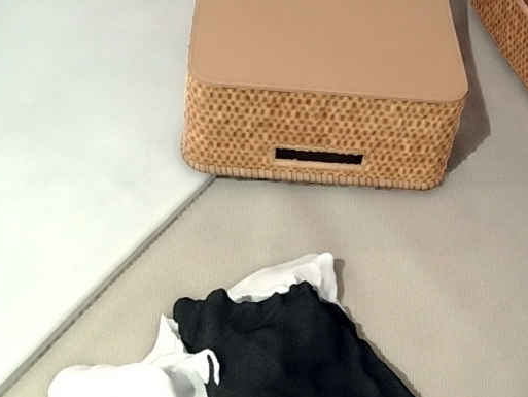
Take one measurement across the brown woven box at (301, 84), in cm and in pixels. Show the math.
Real size ≈ 26.8 cm
Endpoints: (186, 76), (466, 97)
Size in pixels = √((466 - 186)² + (97 - 76)²) = 281 px
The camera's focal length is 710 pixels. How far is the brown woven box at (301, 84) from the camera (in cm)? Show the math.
Distance = focal length × real size / size in pixels = 710 × 26.8 / 281 = 67.7 cm
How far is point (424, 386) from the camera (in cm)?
66.2
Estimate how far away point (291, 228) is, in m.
0.751
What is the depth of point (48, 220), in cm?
72.3
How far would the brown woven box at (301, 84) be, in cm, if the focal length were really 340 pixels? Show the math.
Distance = focal length × real size / size in pixels = 340 × 26.8 / 281 = 32.4 cm
